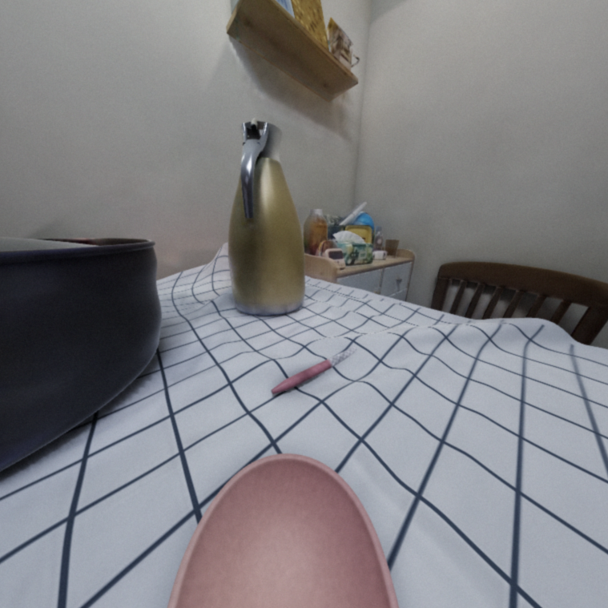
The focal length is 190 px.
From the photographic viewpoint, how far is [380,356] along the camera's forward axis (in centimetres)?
21.1

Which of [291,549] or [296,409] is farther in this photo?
[296,409]

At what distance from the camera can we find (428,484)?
0.109 meters

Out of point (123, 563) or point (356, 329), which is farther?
point (356, 329)

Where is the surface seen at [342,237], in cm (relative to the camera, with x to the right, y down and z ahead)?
(14.0, -24.1, 66.6)

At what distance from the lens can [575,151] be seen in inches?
20.70

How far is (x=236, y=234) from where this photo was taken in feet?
0.940

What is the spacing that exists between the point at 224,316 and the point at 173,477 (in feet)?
0.753

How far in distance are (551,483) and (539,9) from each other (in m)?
1.151

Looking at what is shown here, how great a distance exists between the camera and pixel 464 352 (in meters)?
0.226

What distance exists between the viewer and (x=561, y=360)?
8.47 inches

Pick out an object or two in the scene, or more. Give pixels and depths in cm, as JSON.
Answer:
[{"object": "red pen", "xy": [284, 385], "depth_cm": 16.9}, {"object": "wooden chair", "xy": [556, 283], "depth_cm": 55.2}, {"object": "gold thermos jug", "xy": [276, 284], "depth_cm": 30.3}]

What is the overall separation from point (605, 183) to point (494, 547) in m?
0.963

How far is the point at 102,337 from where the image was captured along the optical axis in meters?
0.134

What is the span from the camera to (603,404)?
0.161m

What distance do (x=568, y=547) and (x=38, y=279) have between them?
293 millimetres

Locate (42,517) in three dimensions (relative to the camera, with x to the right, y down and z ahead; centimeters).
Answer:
(-12.7, 10.4, 9.4)

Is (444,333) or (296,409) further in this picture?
(444,333)
